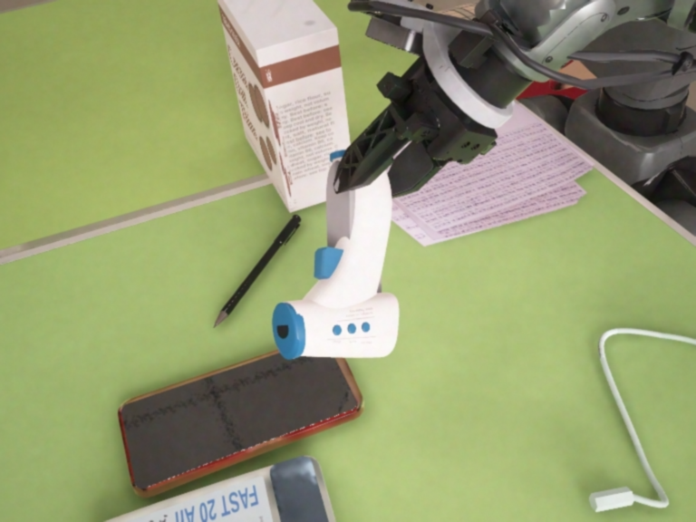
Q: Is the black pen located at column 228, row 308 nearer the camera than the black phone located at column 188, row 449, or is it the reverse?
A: black phone
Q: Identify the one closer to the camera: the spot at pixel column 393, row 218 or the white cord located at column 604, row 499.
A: white cord located at column 604, row 499
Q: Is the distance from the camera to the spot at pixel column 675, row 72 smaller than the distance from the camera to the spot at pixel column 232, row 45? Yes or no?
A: yes
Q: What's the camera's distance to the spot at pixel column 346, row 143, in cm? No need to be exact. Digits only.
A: 63
